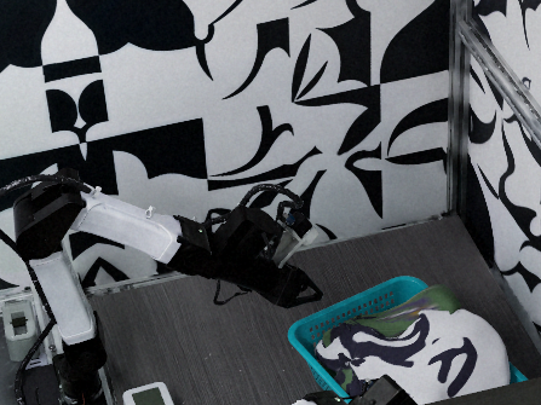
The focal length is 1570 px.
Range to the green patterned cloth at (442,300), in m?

About 2.56 m.

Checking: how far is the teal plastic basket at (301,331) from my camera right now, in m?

Its depth is about 2.60 m.

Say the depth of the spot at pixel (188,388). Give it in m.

About 2.64 m from the camera.

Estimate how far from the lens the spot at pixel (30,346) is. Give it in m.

About 2.69 m from the camera.

